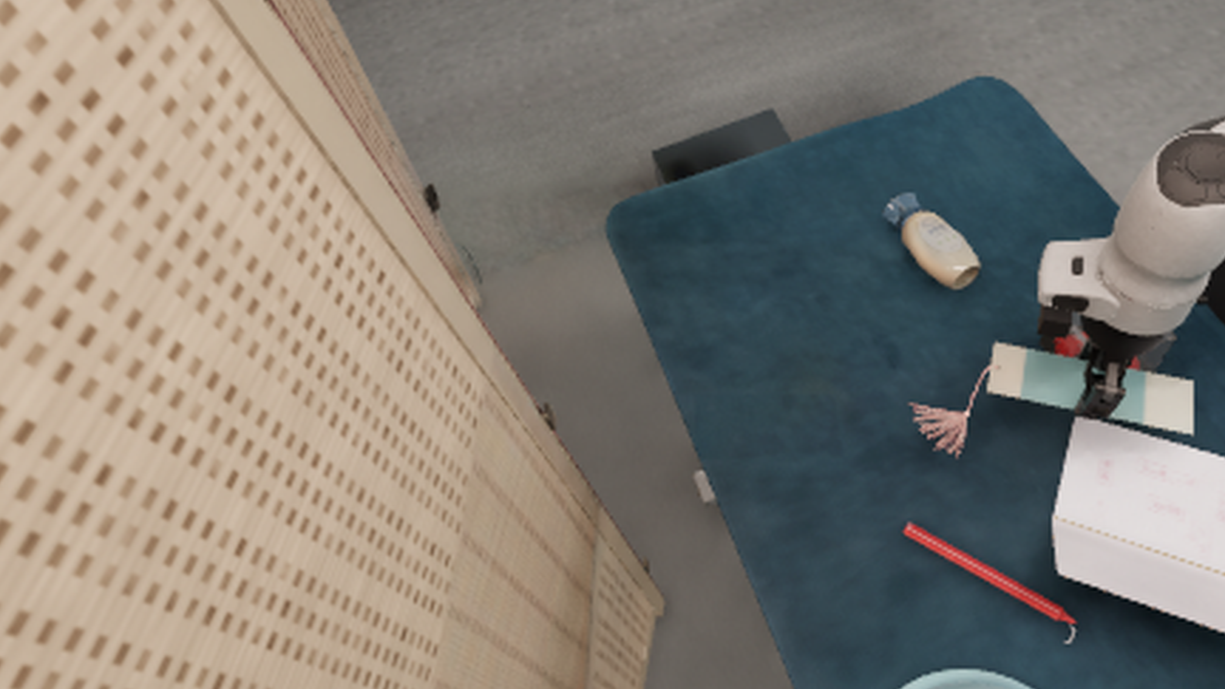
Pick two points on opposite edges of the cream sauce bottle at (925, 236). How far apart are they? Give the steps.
Real span ≈ 15.5 cm
Edge pixels: (890, 201), (969, 280)
Span in the image = √((969 - 890)² + (280 - 201)²) = 112 px
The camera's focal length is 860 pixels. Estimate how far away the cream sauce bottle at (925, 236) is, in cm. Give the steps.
Distance = focal length · real span / span in the image = 860 · 15.5 / 112 = 119.0 cm
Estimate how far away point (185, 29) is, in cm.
46.4
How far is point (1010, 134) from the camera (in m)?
1.326
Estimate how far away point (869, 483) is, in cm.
103.2
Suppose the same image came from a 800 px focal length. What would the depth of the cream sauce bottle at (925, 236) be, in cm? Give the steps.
Distance = focal length · real span / span in the image = 800 · 15.5 / 112 = 110.7 cm
